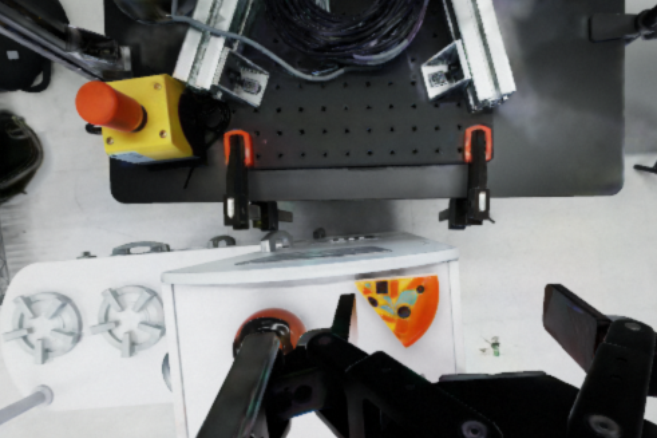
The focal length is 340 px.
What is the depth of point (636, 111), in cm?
109.2
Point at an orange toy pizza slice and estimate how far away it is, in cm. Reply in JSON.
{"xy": [406, 304], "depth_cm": 27.5}
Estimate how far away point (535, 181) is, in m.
0.396
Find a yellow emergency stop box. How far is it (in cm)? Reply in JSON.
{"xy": [163, 121], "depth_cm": 33.3}
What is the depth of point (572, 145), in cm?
39.4
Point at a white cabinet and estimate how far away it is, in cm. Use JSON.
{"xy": [419, 253], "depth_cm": 25.9}
